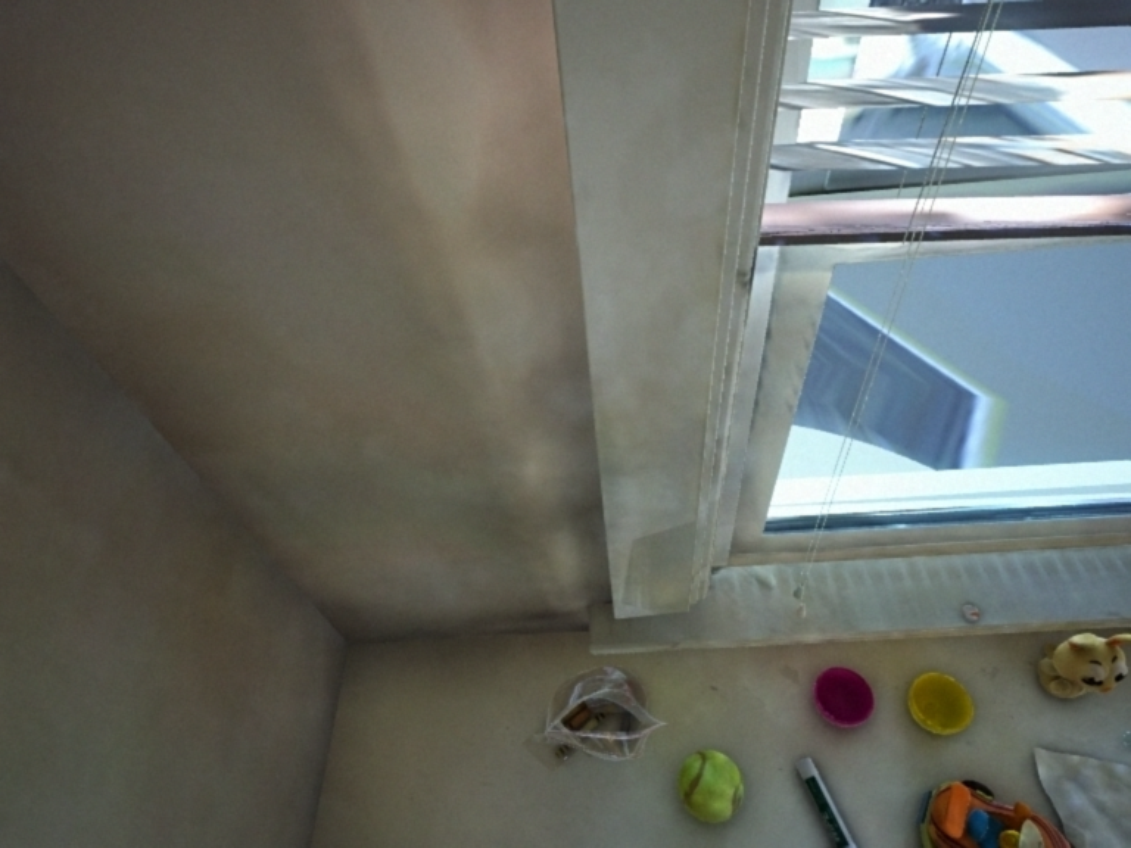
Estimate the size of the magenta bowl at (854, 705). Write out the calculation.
Real size ≈ 6.2 cm
Edge pixels: (844, 668), (844, 726)
Size in the image = 726 − 668 = 58 px
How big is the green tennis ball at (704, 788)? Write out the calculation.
Real size ≈ 6.2 cm
Edge pixels: (682, 800), (739, 772)
Size in the image = √((739 − 682)² + (800 − 772)²) = 64 px
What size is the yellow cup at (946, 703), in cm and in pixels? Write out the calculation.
Real size ≈ 6.3 cm
Edge pixels: (908, 703), (971, 703)
Size in the image = 971 − 908 = 63 px
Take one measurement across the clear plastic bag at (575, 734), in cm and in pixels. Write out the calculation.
Real size ≈ 13.6 cm
Edge pixels: (536, 759), (644, 692)
Size in the image = √((644 − 536)² + (759 − 692)²) = 127 px
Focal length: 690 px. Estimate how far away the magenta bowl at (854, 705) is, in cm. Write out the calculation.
Depth = focal length × real size ÷ size in the image = 690 × 6.2 ÷ 58 = 73.8 cm
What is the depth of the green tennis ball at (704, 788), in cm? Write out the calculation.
Depth = focal length × real size ÷ size in the image = 690 × 6.2 ÷ 64 = 66.8 cm
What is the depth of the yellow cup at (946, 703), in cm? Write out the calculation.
Depth = focal length × real size ÷ size in the image = 690 × 6.3 ÷ 63 = 69.0 cm
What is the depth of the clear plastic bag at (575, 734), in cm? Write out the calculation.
Depth = focal length × real size ÷ size in the image = 690 × 13.6 ÷ 127 = 73.9 cm
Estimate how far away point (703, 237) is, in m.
0.374
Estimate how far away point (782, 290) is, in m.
0.474
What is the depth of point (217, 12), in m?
0.309
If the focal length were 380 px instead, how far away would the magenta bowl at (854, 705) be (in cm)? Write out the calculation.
Depth = focal length × real size ÷ size in the image = 380 × 6.2 ÷ 58 = 40.6 cm
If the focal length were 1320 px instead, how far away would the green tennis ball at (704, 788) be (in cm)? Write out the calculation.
Depth = focal length × real size ÷ size in the image = 1320 × 6.2 ÷ 64 = 127.9 cm
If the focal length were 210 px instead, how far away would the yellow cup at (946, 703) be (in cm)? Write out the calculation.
Depth = focal length × real size ÷ size in the image = 210 × 6.3 ÷ 63 = 21.0 cm
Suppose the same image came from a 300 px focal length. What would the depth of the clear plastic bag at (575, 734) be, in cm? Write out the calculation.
Depth = focal length × real size ÷ size in the image = 300 × 13.6 ÷ 127 = 32.1 cm
